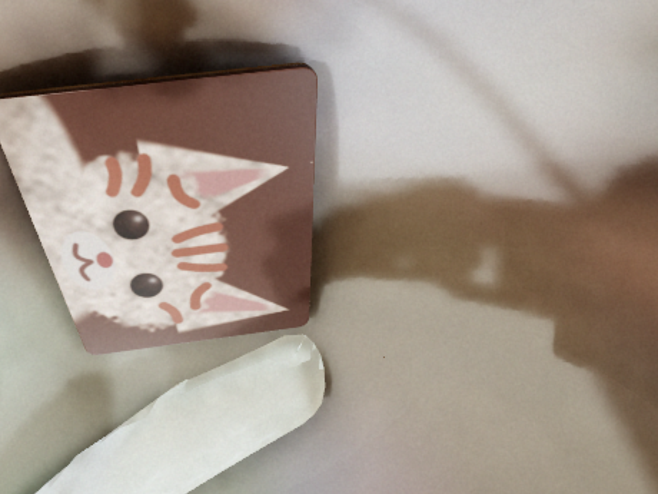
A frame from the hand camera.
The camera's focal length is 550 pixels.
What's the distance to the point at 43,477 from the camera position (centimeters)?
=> Around 18.6 cm
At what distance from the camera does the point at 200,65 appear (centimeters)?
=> Around 13.5 cm
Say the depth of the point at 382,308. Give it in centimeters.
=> Around 19.7 cm
